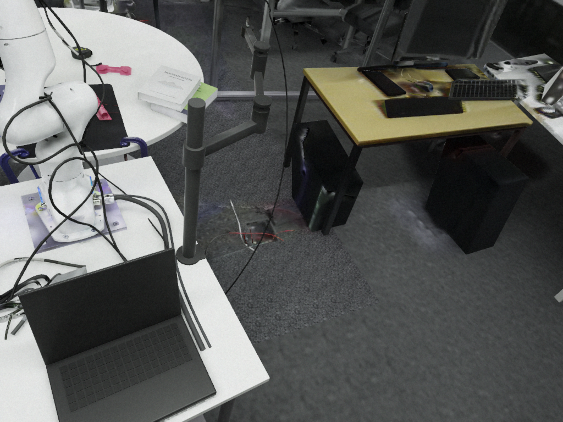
Of the white book seen at x=175, y=94 and the laptop seen at x=109, y=350, the camera is closer to the laptop.
Of the surface at x=121, y=387 and the surface at x=113, y=239, the camera is closer to the surface at x=121, y=387.
Of the surface at x=155, y=357 and the surface at x=123, y=87, the camera is closer to the surface at x=155, y=357.
Of the surface at x=43, y=17 and the surface at x=18, y=66, the camera is closer to the surface at x=18, y=66.
